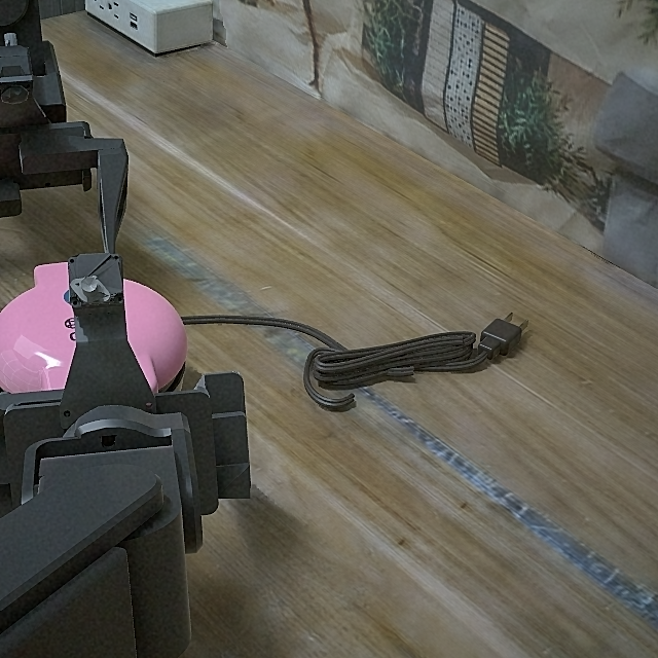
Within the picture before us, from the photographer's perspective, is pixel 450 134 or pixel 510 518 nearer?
pixel 510 518

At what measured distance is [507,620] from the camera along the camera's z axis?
2.193 feet

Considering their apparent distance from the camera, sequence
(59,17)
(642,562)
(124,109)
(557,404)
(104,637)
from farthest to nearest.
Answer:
(59,17) → (124,109) → (557,404) → (642,562) → (104,637)

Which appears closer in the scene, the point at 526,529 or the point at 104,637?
the point at 104,637

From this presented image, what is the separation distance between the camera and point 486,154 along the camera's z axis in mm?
1039

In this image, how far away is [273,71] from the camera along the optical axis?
1.252 m

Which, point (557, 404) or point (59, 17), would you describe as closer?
point (557, 404)

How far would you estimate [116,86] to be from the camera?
1197 millimetres

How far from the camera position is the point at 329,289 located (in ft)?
3.035

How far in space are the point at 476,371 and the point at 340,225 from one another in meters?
0.209

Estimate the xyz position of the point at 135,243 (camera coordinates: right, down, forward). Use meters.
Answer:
(-0.149, -0.066, 0.965)

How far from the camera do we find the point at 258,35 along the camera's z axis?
1.229m

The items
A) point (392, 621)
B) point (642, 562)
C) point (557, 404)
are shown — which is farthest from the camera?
point (557, 404)

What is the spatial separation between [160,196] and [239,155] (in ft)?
0.324

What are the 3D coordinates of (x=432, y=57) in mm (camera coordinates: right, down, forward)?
(85, -224, 1032)

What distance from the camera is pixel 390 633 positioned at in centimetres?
65.7

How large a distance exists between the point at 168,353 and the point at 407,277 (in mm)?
256

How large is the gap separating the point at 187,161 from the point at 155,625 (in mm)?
656

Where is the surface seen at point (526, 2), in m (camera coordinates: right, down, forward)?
(0.146, -0.240, 0.921)

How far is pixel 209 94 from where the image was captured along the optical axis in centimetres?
119.4

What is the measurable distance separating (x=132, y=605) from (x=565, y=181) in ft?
1.976

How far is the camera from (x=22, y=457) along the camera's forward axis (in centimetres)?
61.9

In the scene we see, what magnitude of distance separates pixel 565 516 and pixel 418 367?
157 mm
